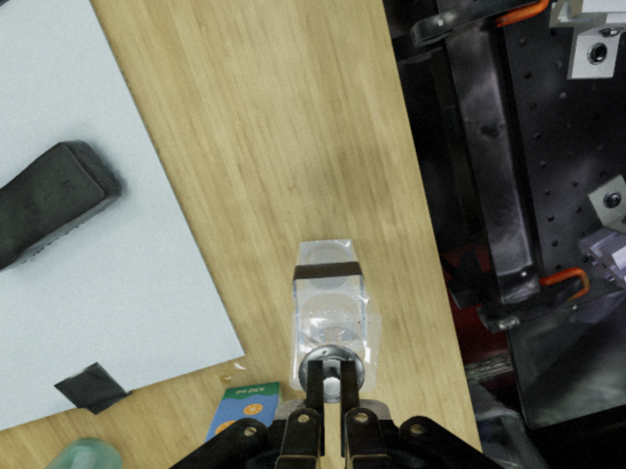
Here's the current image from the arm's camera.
| lateral move to align with the black block near column 29, row 202 | left by 224mm |
| viewer distance to the black block near column 29, row 202 | 289mm |
